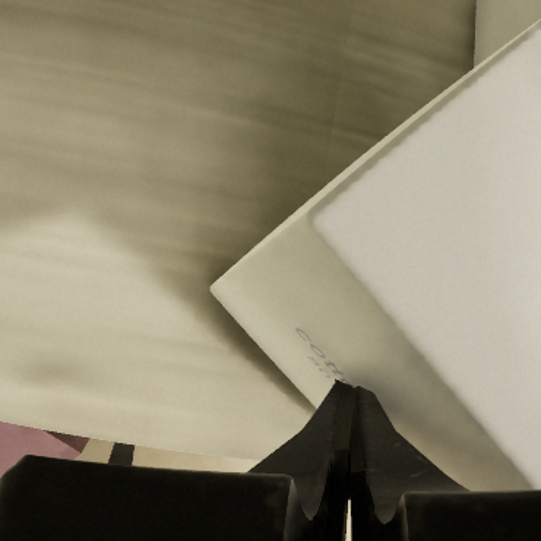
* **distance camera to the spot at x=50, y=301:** 21.6 cm
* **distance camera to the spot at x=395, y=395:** 11.7 cm
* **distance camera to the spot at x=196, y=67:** 23.8 cm
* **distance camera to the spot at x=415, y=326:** 8.7 cm
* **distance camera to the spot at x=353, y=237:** 8.6 cm
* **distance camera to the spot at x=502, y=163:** 9.3 cm
